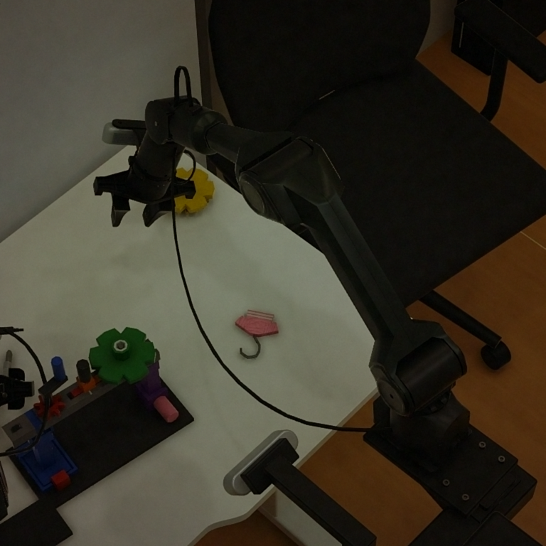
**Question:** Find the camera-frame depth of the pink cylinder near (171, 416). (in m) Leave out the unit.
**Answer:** 1.93

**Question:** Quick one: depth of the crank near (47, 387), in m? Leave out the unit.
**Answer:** 1.79

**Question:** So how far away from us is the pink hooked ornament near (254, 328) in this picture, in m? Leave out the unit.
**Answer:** 2.05

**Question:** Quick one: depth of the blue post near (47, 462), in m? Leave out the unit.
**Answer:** 1.89

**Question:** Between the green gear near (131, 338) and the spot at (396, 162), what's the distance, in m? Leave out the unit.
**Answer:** 0.92

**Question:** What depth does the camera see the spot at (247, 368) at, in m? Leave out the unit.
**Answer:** 2.01

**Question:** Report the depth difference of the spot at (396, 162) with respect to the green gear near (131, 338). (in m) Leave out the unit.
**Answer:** 0.77

